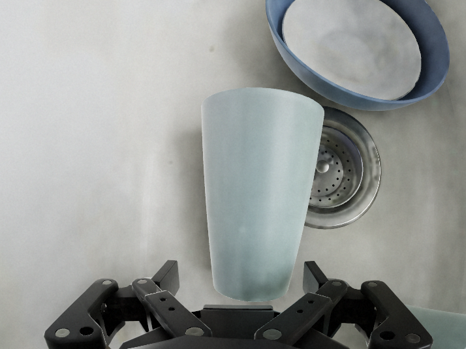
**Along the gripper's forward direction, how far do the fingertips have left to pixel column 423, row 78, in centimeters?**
I'd say 1.4 cm.

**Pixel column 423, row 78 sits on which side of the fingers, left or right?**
My answer: right.

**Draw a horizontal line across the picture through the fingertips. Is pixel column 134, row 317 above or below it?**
In the picture, pixel column 134, row 317 is below the fingertips.

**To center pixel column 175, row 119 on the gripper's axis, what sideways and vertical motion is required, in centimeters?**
Move 6.2 cm left and 11.9 cm up.

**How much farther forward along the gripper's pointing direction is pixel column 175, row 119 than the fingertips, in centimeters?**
About 5.2 cm along the axis.

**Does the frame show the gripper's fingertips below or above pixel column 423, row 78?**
In the frame, the gripper's fingertips are below pixel column 423, row 78.

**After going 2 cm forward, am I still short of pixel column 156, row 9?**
yes

